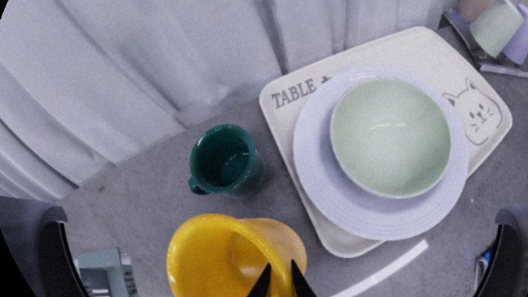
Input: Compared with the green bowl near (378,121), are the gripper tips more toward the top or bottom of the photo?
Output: Bottom.
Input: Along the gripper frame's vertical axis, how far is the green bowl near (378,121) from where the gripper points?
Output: 4.2 cm up.
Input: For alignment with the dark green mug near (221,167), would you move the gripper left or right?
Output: Left.
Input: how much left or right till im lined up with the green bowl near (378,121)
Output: 12.7 cm right.
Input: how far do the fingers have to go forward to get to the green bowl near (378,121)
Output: 17.2 cm.
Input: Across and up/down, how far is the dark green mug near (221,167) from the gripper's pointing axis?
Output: 8.2 cm left, then 2.5 cm down.
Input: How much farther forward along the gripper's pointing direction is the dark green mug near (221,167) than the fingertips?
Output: 18.2 cm.
